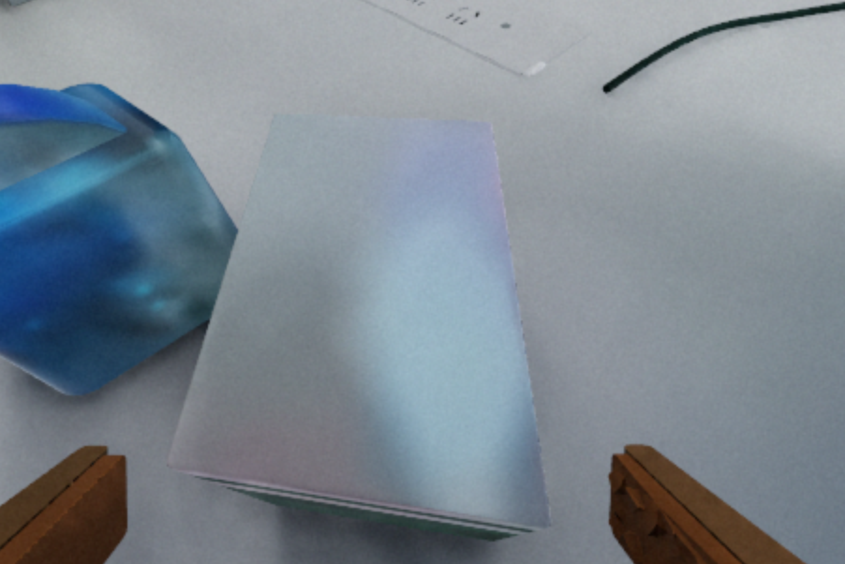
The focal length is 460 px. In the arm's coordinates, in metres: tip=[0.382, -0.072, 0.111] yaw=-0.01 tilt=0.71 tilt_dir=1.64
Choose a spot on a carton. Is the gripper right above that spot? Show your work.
Carton: at (424, 409)
Where the gripper would land: (389, 541)
Offset right in the picture ≈ 0.010 m
Offset up in the picture ≈ 0.015 m
Picture right, in the arm's axes = (cos(yaw), sin(yaw)) = (cos(-0.01), sin(-0.01)) = (1.000, -0.010)
Picture up, in the arm's axes = (-sin(yaw), cos(yaw)) = (0.010, 1.000)
Move = offset right × picture right + offset up × picture up = 0.010 × (1.000, -0.010) + 0.015 × (0.010, 1.000) = (0.010, 0.015) m
Target = tip + move = (0.382, -0.072) + (0.010, 0.015) = (0.392, -0.057) m
Distance to move = √(0.010² + 0.015²) = 0.018 m
Lined up (within 0.02 m)? 0.018 < 0.02, so yes
